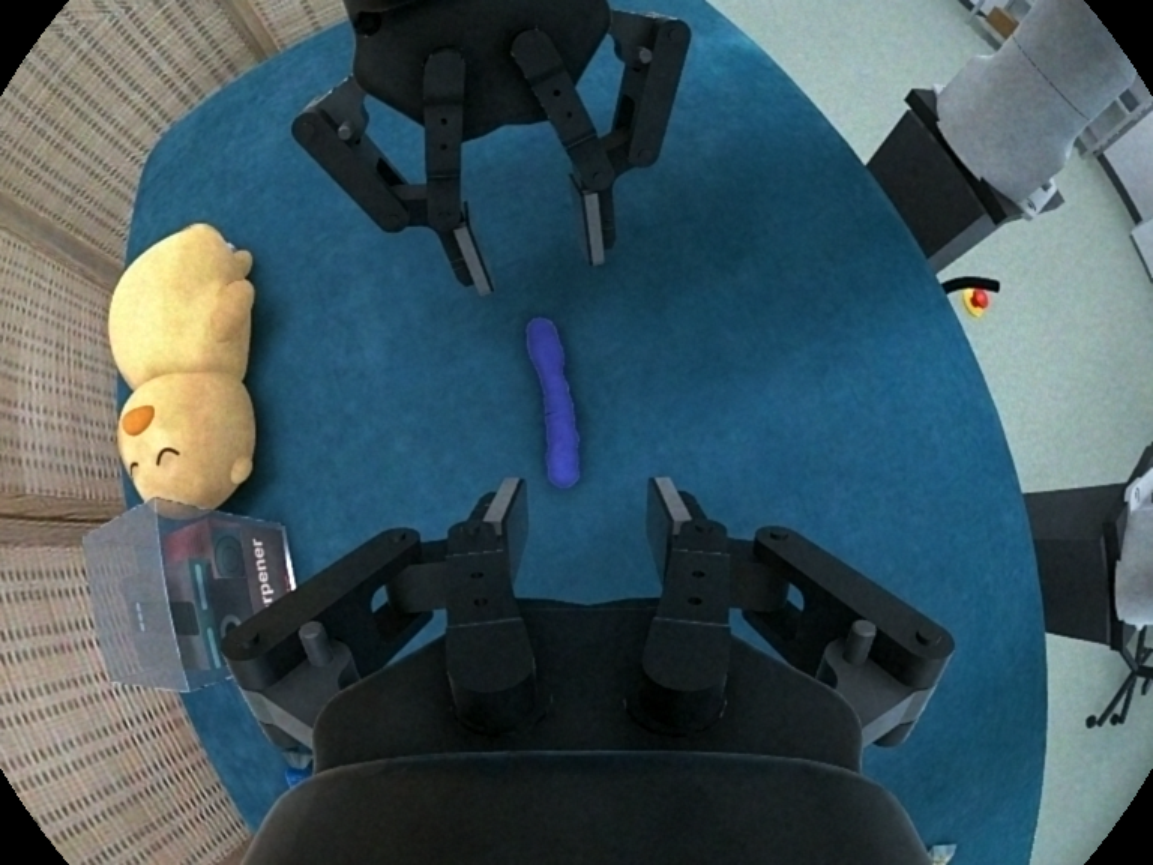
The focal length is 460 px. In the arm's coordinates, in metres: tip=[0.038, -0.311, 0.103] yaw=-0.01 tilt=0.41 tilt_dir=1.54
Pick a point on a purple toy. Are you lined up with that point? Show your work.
Purple toy: at (547, 340)
Going straight down, the gripper lands at: (585, 508)
Error right in the picture ≈ -0.021 m
Error up in the picture ≈ 0.093 m
Picture right, in the arm's axes = (cos(yaw), sin(yaw)) = (cos(-0.01), sin(-0.01)) = (1.000, -0.010)
Picture up, in the arm's axes = (-sin(yaw), cos(yaw)) = (0.010, 1.000)
Move = error right × picture right + error up × picture up = -0.021 × (1.000, -0.010) + 0.093 × (0.010, 1.000) = (-0.020, 0.093) m
Goal = tip + move = (0.038, -0.311) + (-0.020, 0.093) = (0.018, -0.218) m
Distance to move = √((-0.020)² + 0.093²) = 0.095 m
Lined up (within 0.02 m)? 0.095 ≥ 0.02, so no
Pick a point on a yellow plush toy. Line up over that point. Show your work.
Yellow plush toy: at (201, 457)
Going straight down, the gripper lands at: (585, 508)
Error right in the picture ≈ -0.219 m
Error up in the picture ≈ 0.021 m
Picture right, in the arm's axes = (cos(yaw), sin(yaw)) = (cos(-0.01), sin(-0.01)) = (1.000, -0.010)
Picture up, in the arm's axes = (-sin(yaw), cos(yaw)) = (0.010, 1.000)
Move = error right × picture right + error up × picture up = -0.219 × (1.000, -0.010) + 0.021 × (0.010, 1.000) = (-0.219, 0.023) m
Goal = tip + move = (0.038, -0.311) + (-0.219, 0.023) = (-0.181, -0.288) m
Distance to move = √((-0.219)² + 0.023²) = 0.220 m
Lined up before the move (within 0.02 m)? 0.220 ≥ 0.02, so no
